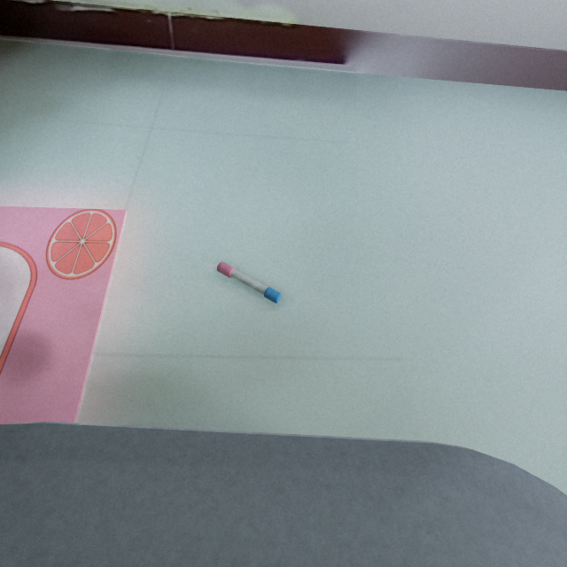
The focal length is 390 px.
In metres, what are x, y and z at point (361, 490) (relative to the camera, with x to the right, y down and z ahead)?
(0.049, 0.130, 0.244)

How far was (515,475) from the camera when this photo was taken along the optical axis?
10.71 inches

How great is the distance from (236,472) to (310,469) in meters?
0.048

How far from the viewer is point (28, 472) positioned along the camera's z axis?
0.233 meters

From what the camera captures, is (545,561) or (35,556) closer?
(35,556)

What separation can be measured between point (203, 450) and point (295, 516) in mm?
72

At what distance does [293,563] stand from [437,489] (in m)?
0.102

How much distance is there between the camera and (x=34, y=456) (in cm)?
24.1

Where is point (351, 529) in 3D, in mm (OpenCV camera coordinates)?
(40, 144, 228)

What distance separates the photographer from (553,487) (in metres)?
0.273

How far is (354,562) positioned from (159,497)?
0.118 meters

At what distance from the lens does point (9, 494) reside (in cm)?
22.4

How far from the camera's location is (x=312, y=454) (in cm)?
26.4

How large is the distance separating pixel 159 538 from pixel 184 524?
14 mm

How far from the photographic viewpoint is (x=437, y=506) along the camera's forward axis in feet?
0.794

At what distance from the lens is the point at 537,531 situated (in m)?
0.240

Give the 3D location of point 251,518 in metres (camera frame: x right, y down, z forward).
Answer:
(-0.019, 0.137, 0.227)

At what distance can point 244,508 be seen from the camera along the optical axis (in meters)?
0.231

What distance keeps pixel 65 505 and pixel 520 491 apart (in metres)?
0.287

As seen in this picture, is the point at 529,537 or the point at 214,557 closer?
the point at 214,557

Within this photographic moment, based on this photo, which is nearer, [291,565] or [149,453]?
[291,565]
